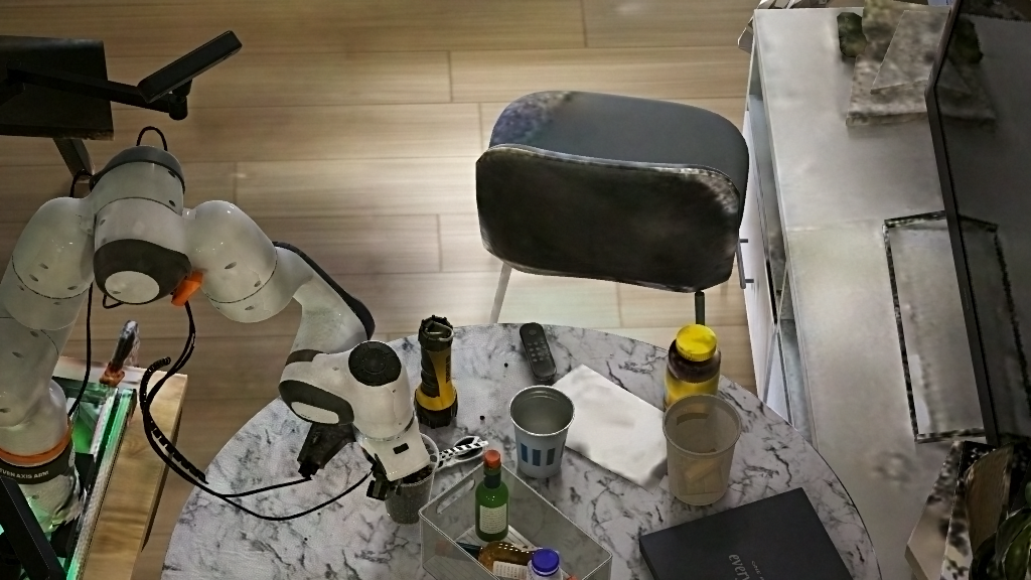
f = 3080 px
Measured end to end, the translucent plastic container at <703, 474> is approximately 0.17 metres.
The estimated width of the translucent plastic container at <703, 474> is 0.10 metres.
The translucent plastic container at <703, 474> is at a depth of 4.52 metres.
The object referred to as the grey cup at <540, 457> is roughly 0.14 metres long.
